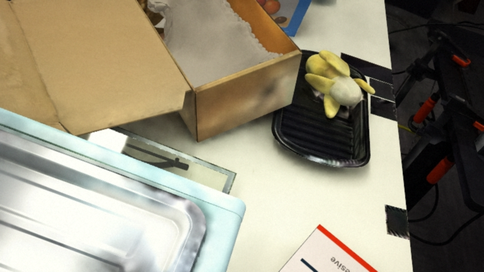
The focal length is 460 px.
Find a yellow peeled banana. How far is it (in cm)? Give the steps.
Position in the image: (327, 65)
Endpoints: (320, 51), (351, 105)
Size in the image = sqrt((351 - 320)^2 + (105 - 51)^2) = 62 px
True size: about 10.0 cm
Depth = focal length * true size / size in the image = 460 * 10.0 / 62 = 74.2 cm
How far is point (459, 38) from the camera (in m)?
1.16
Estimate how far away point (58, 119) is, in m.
0.49
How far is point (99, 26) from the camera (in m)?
0.60
